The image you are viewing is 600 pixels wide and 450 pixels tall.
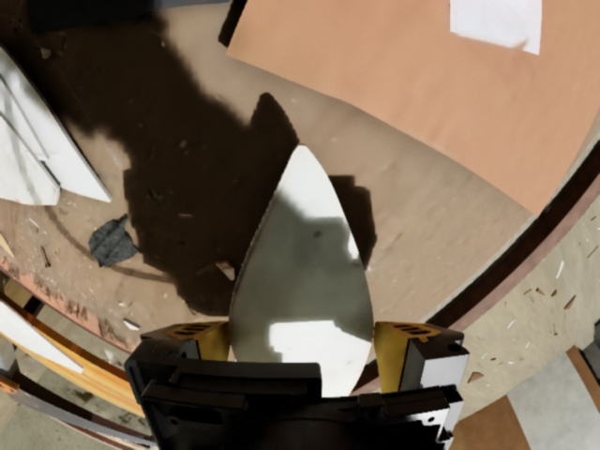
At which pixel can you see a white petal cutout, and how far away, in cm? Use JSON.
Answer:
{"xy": [319, 288], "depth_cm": 14.5}

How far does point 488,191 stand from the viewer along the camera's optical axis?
0.172 meters

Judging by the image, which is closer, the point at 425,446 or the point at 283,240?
the point at 425,446

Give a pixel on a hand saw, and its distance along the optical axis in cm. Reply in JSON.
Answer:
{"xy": [58, 413], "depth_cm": 38.6}

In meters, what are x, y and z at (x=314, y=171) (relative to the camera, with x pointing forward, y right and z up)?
(0.114, 0.006, 0.021)

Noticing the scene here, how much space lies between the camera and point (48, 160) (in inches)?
5.65

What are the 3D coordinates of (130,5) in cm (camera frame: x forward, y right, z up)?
(10.6, -8.5, 11.0)

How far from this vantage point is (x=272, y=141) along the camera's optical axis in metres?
0.153

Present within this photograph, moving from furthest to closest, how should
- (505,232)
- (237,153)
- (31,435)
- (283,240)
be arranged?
(31,435), (505,232), (237,153), (283,240)

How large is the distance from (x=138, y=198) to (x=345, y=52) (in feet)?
0.467

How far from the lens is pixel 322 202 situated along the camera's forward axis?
121 mm

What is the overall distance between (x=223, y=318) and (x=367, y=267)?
117 millimetres

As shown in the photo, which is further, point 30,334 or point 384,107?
point 30,334

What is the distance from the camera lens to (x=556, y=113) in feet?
0.384

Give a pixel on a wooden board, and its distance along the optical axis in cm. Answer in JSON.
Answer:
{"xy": [109, 379], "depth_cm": 26.2}

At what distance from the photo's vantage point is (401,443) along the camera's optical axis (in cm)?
8.1

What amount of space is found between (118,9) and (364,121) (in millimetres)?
144

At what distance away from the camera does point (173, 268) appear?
7.73 inches

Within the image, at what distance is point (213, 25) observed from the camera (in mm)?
120

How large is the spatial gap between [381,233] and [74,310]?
10.99 inches
